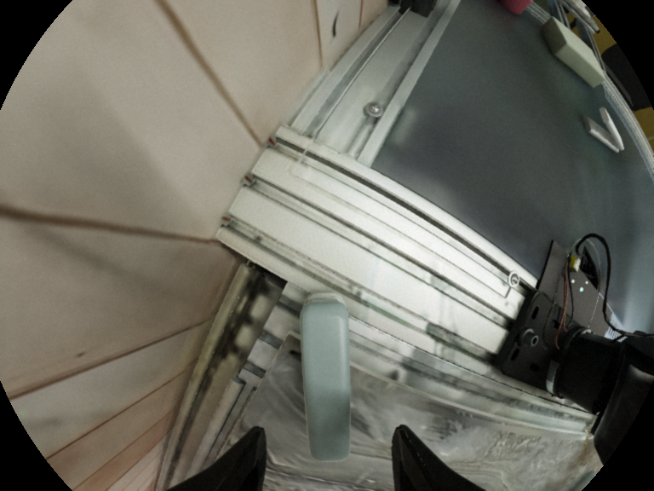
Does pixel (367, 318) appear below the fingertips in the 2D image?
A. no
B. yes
A
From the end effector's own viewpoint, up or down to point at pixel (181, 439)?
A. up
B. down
B
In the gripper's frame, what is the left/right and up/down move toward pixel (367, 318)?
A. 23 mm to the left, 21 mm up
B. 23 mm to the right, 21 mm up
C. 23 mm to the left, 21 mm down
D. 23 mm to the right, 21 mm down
B
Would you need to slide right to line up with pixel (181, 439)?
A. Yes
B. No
B
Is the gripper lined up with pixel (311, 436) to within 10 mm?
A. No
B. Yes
A
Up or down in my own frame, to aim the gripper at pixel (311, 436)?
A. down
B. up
A
